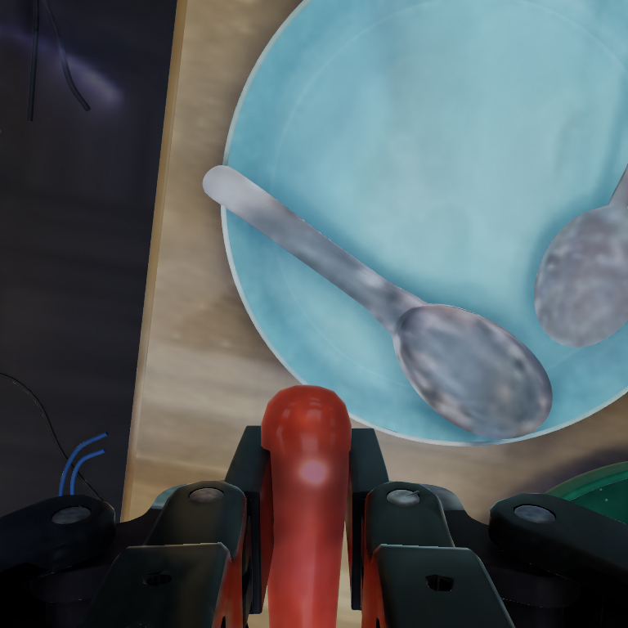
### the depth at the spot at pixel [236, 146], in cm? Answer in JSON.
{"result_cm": 20.1}

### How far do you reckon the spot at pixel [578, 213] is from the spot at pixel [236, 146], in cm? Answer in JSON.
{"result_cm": 13.5}

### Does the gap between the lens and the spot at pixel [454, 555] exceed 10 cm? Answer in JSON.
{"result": false}

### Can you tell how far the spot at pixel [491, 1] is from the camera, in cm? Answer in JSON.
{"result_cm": 20.4}

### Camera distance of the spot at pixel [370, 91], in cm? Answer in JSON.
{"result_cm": 21.1}

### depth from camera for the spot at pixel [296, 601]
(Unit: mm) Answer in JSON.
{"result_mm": 119}

